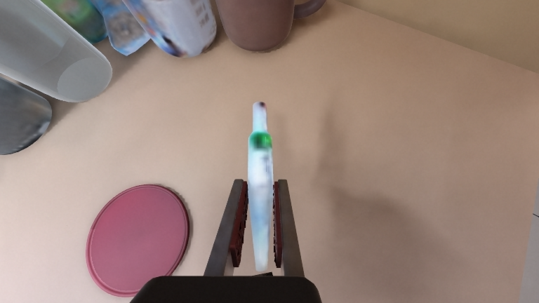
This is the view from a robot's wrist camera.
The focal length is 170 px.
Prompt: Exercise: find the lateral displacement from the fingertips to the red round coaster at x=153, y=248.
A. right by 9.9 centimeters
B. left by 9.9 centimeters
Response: B

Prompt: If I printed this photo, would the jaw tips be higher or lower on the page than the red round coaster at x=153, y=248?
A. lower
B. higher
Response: B

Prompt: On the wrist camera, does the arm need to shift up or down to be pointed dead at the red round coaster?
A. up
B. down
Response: B

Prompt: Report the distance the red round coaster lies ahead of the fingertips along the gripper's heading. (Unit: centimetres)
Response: 0.8 centimeters

